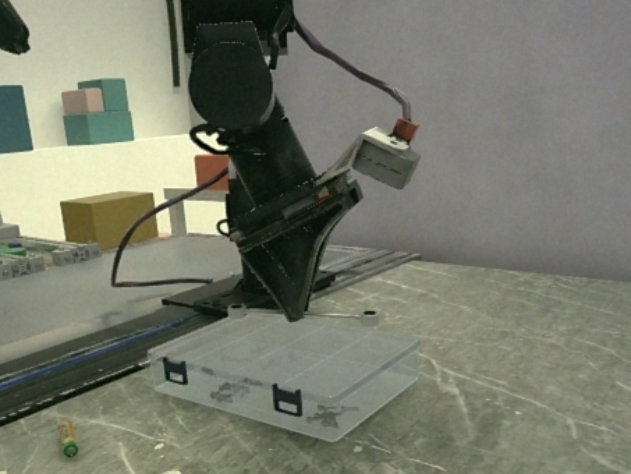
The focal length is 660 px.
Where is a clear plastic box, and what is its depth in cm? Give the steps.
Pixel: (250, 352)
Edge pixels: (147, 351), (398, 393)
Apparent size = √((398 − 147)² + (393 − 351)²) = 254 px
True size ≈ 21.0 cm
Depth = focal length × true size / apparent size = 660 × 21.0 / 254 = 54.6 cm
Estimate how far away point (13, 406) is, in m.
0.563
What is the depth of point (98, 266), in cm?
110.9
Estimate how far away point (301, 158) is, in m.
0.524
